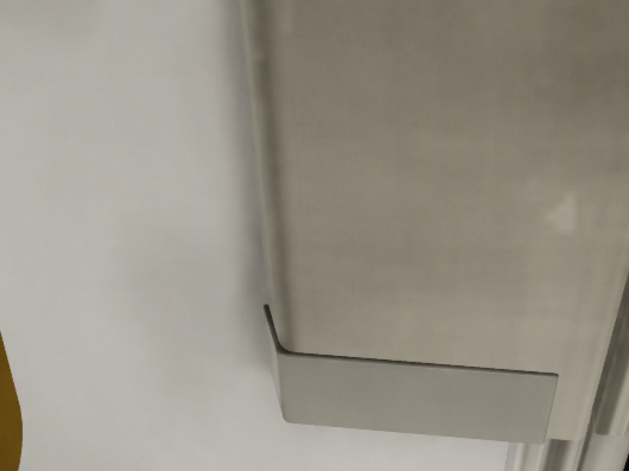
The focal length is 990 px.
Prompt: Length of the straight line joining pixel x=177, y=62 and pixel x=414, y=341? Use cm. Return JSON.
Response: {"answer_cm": 4.3}

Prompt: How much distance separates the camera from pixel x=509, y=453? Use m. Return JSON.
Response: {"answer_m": 0.147}

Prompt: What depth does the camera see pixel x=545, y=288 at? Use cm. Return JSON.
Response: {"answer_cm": 11.0}

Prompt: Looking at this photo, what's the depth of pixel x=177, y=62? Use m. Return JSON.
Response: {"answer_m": 0.106}

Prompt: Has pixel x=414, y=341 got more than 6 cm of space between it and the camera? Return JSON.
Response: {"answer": true}

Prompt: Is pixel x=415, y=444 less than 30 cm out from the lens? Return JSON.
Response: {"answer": true}

